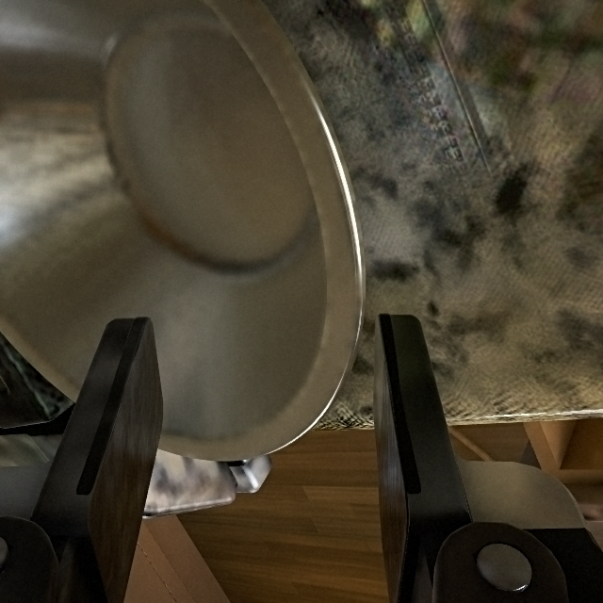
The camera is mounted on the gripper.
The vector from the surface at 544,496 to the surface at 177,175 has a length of 5.9 in.
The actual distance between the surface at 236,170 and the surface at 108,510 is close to 4.8 in.
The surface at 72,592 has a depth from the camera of 2.7 in.
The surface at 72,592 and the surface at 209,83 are 5.4 in apart.
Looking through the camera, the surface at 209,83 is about 6.8 in away.
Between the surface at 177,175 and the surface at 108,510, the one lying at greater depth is the surface at 177,175.
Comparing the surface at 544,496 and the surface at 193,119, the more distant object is the surface at 193,119.
